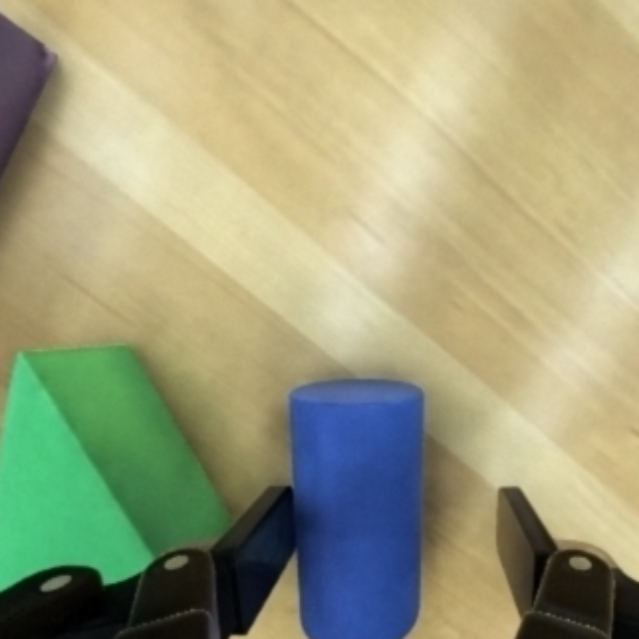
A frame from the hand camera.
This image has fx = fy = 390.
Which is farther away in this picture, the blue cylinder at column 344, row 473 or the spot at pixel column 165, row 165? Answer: It would be the spot at pixel column 165, row 165.
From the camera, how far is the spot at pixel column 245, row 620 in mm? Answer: 82 millimetres from the camera.
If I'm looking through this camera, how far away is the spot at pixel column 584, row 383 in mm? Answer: About 113 millimetres from the camera.
